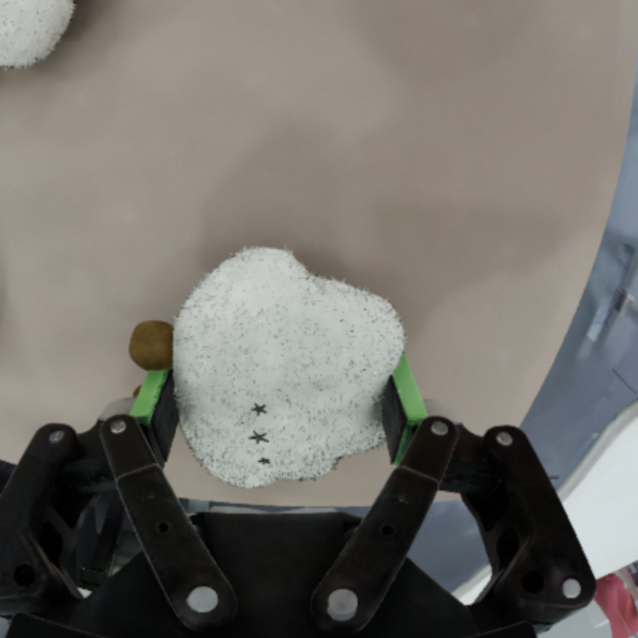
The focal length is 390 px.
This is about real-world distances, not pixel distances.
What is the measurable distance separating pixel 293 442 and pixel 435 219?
0.326 feet

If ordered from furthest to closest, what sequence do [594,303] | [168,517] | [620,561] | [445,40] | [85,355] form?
1. [594,303]
2. [620,561]
3. [85,355]
4. [445,40]
5. [168,517]

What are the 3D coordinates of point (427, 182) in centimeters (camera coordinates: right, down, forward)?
(4.2, -5.1, 13.9)

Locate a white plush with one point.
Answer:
(279,359)

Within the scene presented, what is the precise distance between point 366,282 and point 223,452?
0.286ft

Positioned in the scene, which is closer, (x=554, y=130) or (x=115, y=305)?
(x=554, y=130)

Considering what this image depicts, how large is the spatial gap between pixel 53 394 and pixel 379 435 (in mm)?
176

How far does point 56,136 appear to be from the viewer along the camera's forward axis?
4.54 inches

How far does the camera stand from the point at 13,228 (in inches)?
5.18

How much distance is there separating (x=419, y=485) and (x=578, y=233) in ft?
0.48

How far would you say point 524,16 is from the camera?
104mm

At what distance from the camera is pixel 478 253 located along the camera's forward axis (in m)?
0.16

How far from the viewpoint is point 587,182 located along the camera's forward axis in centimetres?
14.1

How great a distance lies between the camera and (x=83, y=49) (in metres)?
0.10

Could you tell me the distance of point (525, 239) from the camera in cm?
15.4

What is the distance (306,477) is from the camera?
14.6 centimetres

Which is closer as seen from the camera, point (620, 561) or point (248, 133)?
point (248, 133)

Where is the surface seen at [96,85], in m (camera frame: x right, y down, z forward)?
(-0.080, -0.085, 0.108)
